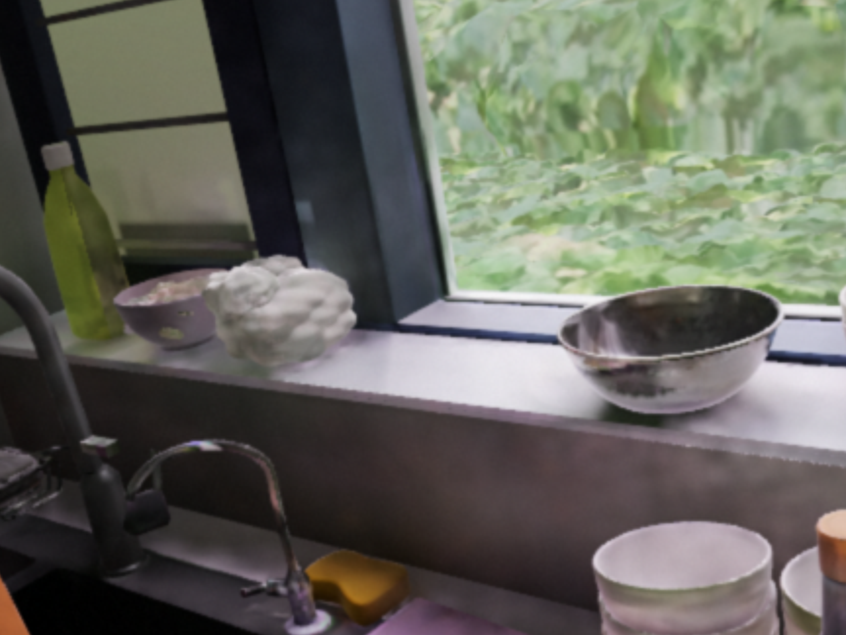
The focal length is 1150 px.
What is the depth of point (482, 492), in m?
0.980
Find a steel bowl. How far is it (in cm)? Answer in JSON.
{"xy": [651, 343], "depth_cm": 94.8}
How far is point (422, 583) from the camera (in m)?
1.046
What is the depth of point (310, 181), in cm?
116.3
